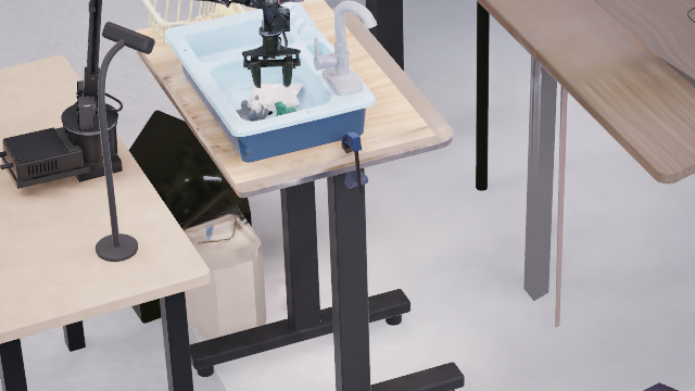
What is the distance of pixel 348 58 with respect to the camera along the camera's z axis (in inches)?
146.46

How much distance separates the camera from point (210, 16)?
405.3 cm

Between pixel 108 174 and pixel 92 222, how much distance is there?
0.19 meters

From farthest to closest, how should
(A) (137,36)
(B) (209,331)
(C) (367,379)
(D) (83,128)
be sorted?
(B) (209,331) > (C) (367,379) > (D) (83,128) > (A) (137,36)

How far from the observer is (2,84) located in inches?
156.85

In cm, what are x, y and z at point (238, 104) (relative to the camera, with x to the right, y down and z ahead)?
(-19.7, -16.4, 378.7)

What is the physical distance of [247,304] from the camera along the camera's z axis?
433.9 cm

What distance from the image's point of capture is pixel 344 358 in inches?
159.12

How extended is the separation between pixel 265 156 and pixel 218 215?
75.5 centimetres

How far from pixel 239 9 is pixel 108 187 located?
0.73 meters

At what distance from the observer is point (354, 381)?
13.394 feet

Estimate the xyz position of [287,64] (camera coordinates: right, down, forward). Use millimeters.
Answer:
(-105, -228, 3650)

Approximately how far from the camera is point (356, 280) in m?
3.95

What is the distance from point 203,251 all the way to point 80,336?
319 mm

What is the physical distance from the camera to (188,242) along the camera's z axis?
3.54m

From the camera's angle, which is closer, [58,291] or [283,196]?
[58,291]

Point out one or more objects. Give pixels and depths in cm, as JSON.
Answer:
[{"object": "blue clamp", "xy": [353, 176], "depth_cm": 370.8}, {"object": "grey toy faucet", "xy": [332, 62], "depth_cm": 371.1}]

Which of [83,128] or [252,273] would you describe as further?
[252,273]
